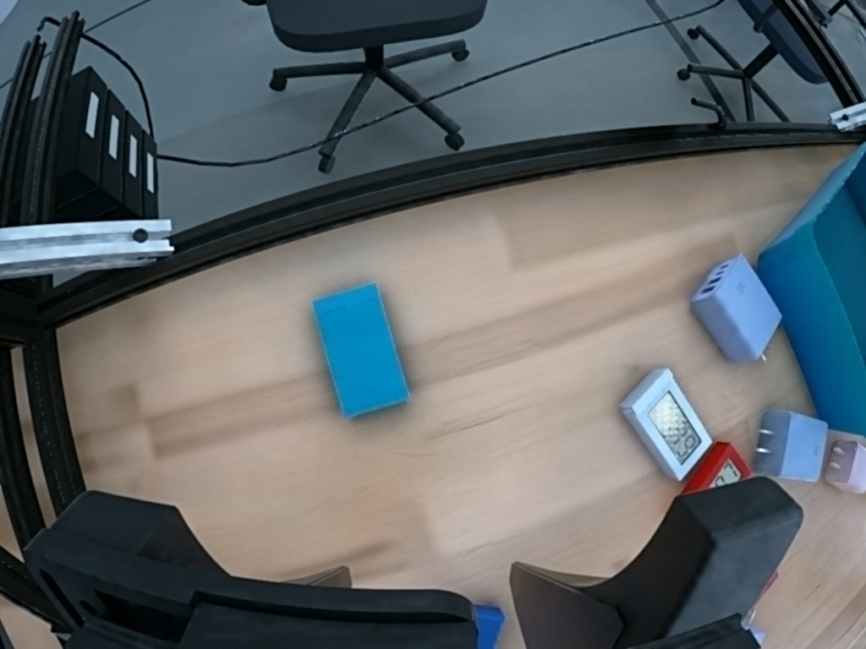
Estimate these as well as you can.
In the tool frame, the white timer at pixel (652, 417) is offset from the fingertips by 128 millimetres right, 17 millimetres up and 82 millimetres forward.
Taken left-right from the claw, the light blue charger at pixel (751, 329) is located 202 millimetres right.
The separation between the fingertips and the bright blue block at pixel (363, 360) measures 106 millimetres.
To line up with the pink charger cube at pixel (841, 472), the gripper must shift right.
